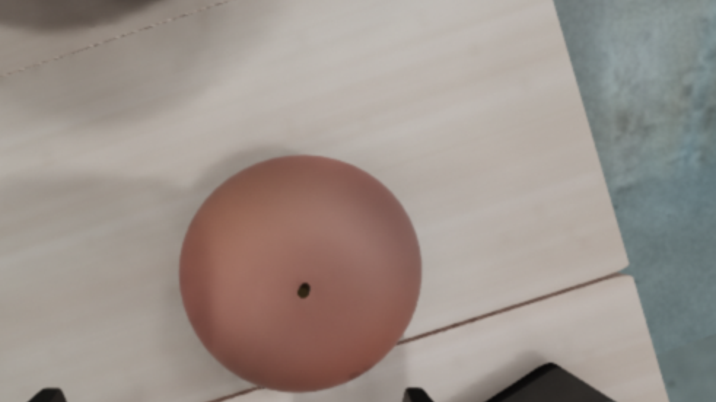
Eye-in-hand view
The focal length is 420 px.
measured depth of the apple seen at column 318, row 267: 10.2 centimeters
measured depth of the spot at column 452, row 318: 17.7 centimeters
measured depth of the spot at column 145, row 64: 15.2 centimeters
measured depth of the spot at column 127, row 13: 15.1 centimeters
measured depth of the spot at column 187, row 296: 10.5 centimeters
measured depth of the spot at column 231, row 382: 16.1 centimeters
